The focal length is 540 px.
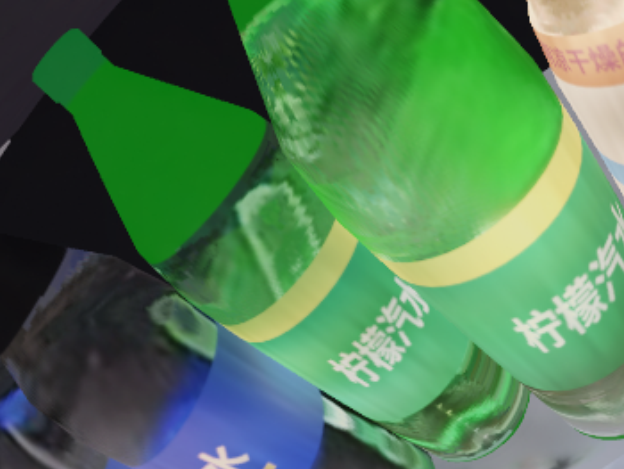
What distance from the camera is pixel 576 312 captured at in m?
0.19

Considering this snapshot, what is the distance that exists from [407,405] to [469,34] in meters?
0.20

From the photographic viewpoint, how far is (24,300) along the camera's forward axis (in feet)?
0.70

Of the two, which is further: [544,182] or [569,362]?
[569,362]

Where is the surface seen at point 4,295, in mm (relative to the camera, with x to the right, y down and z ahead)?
(-135, 26, 212)

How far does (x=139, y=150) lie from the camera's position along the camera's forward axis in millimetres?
213

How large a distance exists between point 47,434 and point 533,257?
252 millimetres

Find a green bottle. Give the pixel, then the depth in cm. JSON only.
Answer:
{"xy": [501, 255], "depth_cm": 16.9}

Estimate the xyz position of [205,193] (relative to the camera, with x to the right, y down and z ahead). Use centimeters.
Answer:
(-4.2, -1.6, 21.3)

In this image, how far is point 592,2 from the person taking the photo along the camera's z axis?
5.96 inches

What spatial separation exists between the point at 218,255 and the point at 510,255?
0.379 feet

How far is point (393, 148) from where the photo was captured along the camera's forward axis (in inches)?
5.94

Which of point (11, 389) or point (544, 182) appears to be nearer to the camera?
point (544, 182)

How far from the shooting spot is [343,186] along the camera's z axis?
167 mm

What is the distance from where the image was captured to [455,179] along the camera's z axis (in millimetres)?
154

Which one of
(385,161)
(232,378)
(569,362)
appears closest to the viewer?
(385,161)

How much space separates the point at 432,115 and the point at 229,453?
0.19m

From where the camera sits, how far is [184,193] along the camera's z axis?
0.699ft
